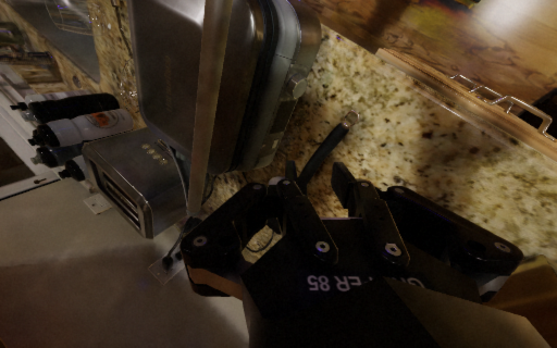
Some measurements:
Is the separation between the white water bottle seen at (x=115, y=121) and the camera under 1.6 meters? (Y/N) Y.
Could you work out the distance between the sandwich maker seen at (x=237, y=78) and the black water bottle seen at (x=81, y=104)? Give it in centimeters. Somewhere around 66.6 centimeters.
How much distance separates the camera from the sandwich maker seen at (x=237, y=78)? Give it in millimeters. That's 260 millimeters.
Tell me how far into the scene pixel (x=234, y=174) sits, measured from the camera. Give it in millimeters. The depth is 549 millimeters.
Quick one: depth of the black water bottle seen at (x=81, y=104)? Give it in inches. That's 24.6 inches.
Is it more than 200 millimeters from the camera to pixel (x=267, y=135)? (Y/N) Y.
